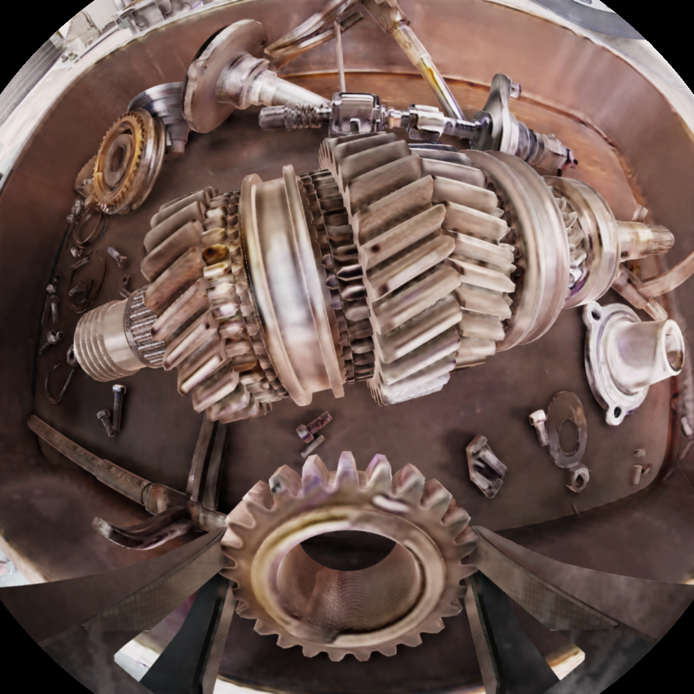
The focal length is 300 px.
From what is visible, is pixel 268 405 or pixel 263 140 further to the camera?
pixel 263 140

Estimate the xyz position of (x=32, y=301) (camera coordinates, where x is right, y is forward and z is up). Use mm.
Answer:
(-298, 163, 43)

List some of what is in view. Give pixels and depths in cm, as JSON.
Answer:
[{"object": "steel selector shaft", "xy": [501, 130], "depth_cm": 13.3}, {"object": "flanged metal shaft", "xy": [238, 74], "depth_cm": 13.4}, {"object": "synchro hub gear", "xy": [126, 141], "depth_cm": 14.5}, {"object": "bearing retainer flange", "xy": [628, 379], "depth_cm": 12.5}, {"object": "steel gear shaft", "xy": [373, 298], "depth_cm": 6.9}, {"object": "steel shift fork lever", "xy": [205, 461], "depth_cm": 14.1}]

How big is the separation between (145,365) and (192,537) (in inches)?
4.50

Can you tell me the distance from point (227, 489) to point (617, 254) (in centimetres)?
24.2

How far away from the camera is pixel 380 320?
0.229 feet

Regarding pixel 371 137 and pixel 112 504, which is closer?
pixel 371 137

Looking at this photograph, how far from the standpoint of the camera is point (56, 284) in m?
0.182

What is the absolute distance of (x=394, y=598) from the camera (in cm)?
6.9

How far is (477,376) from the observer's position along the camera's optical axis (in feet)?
0.514

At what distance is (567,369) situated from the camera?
0.506 feet

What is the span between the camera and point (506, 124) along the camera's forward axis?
13.0cm

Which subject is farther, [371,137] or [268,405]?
[268,405]

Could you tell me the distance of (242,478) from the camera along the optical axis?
0.154m

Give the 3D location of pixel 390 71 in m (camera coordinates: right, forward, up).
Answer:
(0.042, 0.194, 0.263)

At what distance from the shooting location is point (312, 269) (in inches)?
2.71
